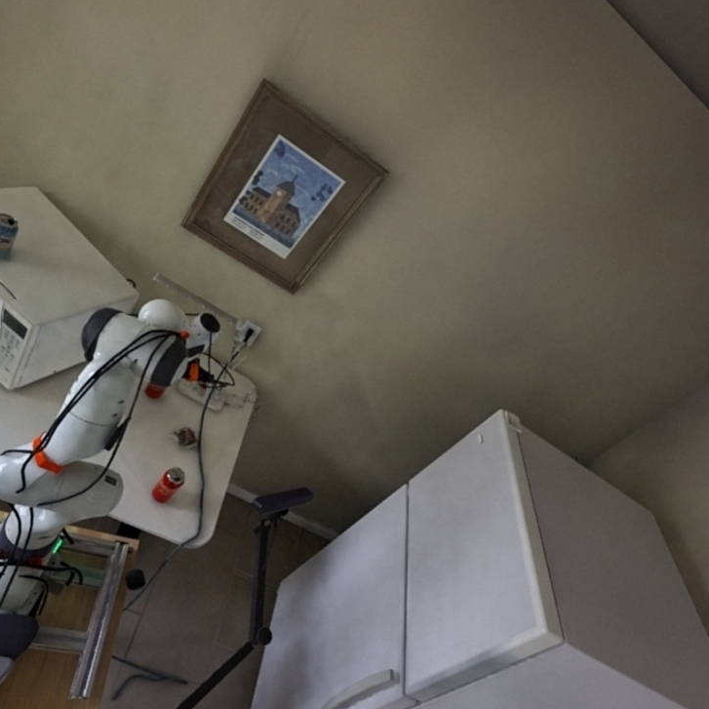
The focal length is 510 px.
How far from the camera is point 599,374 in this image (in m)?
2.106

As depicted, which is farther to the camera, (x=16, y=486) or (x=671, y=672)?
(x=671, y=672)

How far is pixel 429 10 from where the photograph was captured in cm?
138.6

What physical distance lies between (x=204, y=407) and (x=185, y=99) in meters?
1.026

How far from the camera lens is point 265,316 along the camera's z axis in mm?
2002

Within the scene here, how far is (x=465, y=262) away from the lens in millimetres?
1831

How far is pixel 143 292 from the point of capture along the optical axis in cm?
195.7

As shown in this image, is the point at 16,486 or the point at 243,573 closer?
the point at 16,486

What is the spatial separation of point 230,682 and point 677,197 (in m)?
2.463

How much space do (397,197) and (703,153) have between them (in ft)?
3.138

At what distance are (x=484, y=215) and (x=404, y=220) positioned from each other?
27.1 cm

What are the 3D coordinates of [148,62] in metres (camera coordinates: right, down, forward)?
(-0.607, -0.861, 1.485)

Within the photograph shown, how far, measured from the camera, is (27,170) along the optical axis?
5.600 feet

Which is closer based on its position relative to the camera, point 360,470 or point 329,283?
point 329,283

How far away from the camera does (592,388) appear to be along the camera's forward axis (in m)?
2.154

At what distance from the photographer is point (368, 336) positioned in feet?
6.697

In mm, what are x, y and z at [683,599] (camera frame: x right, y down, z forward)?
(1004, 747, 1559)
